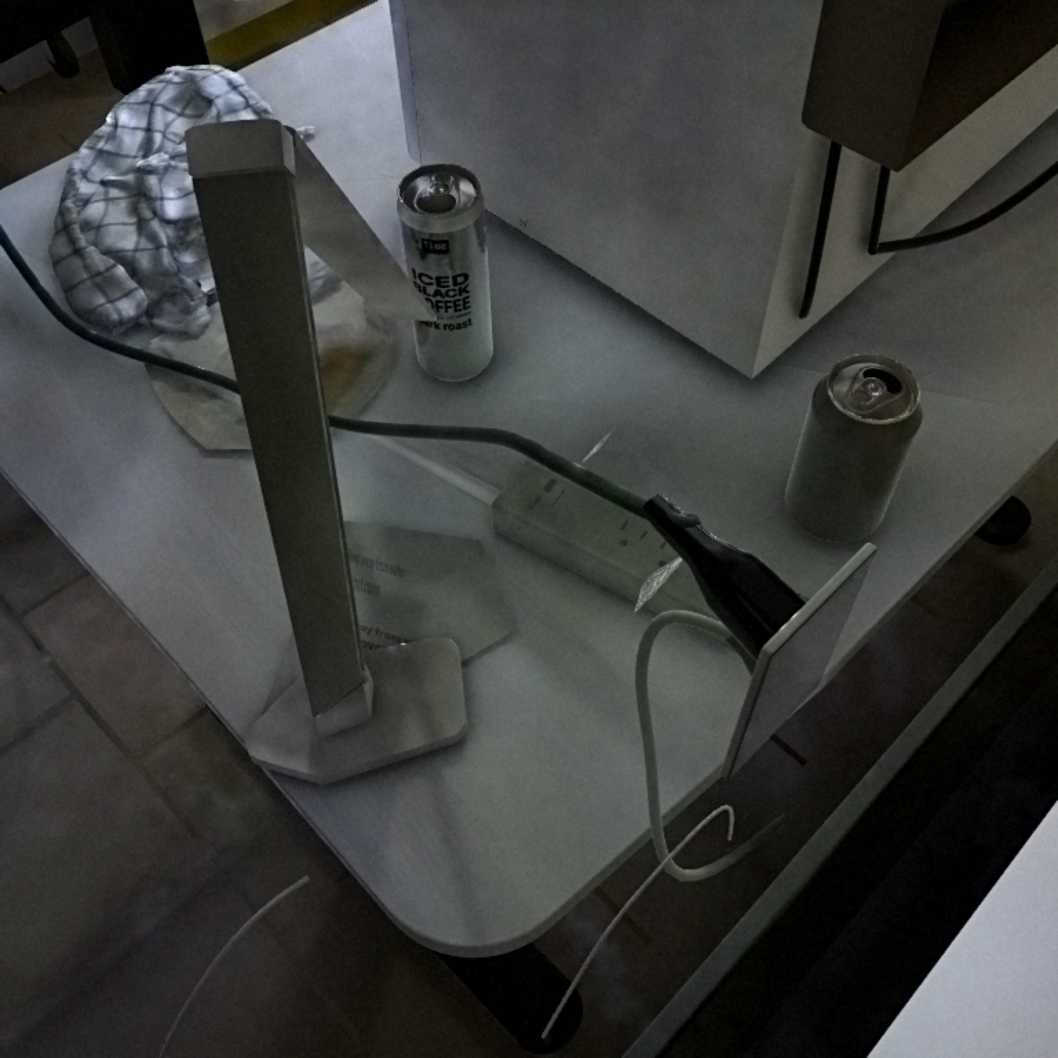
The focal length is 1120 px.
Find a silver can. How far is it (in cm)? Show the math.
Pixel: (451, 342)
Endpoints: (438, 164), (451, 381)
Size in the image = sqrt((451 - 438)^2 + (381 - 164)^2) = 217 px
Actual size ≈ 15.7 cm
Distance = focal length * actual size / size in the image = 1120 * 15.7 / 217 = 81.0 cm
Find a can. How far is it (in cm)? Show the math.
Pixel: (832, 500)
Endpoints: (823, 539), (884, 356)
Size in the image = sqrt((884 - 823)^2 + (539 - 356)^2) = 193 px
Actual size ≈ 12.6 cm
Distance = focal length * actual size / size in the image = 1120 * 12.6 / 193 = 73.1 cm
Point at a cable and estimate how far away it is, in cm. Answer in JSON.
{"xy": [612, 495], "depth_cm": 50.5}
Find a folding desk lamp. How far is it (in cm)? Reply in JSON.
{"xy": [336, 700], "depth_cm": 64.0}
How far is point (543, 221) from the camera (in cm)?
88.2
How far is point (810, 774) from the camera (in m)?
1.447
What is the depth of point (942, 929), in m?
1.333
